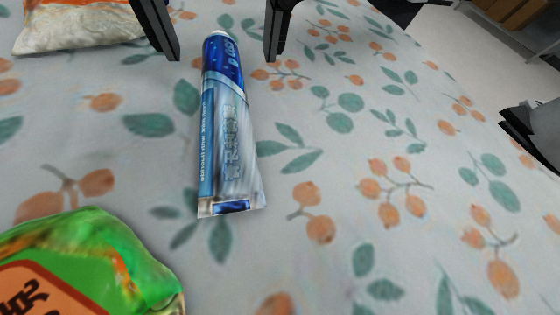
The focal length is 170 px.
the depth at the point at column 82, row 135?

136 mm

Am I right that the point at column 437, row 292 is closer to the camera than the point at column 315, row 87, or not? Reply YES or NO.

YES

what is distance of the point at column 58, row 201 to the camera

114 mm

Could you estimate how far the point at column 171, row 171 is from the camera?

135 mm

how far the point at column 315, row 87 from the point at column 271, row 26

106 mm

